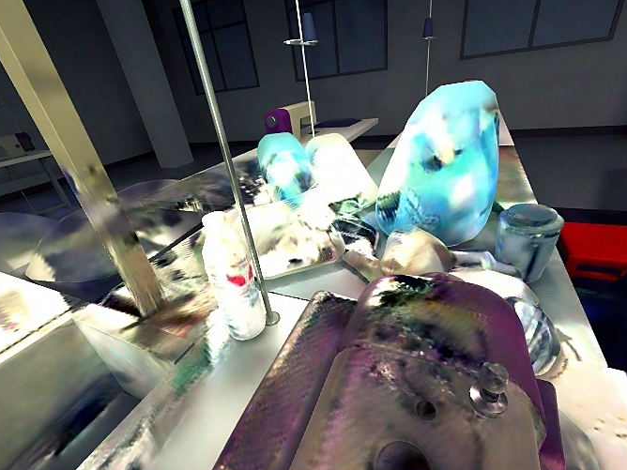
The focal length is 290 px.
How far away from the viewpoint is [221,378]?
422 millimetres

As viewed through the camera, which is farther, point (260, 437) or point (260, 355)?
point (260, 355)

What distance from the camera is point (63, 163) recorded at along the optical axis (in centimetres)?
44.8

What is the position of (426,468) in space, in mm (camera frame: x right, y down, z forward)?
(45, 93, 113)

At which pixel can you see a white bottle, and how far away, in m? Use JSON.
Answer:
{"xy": [232, 261], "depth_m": 0.410}

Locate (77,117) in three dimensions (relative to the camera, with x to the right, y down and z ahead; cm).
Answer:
(-34.3, -17.0, 43.9)

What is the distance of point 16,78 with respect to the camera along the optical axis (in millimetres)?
395

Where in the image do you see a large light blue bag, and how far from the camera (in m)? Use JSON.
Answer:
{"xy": [424, 193], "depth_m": 0.572}

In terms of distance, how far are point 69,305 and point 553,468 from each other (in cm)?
80.9

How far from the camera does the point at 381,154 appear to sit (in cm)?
140.7

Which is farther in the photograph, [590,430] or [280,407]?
[590,430]

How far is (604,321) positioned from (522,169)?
1.987 feet

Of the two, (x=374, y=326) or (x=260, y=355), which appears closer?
(x=374, y=326)

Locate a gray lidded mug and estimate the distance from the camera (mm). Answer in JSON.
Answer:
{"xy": [510, 252], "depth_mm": 489}

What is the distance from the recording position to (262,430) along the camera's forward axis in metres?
0.153

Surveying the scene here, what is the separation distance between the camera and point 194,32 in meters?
0.315

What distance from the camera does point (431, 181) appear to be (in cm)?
56.1

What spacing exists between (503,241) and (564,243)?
827 millimetres

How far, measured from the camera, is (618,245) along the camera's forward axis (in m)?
0.998

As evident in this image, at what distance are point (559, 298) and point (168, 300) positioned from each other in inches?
28.27
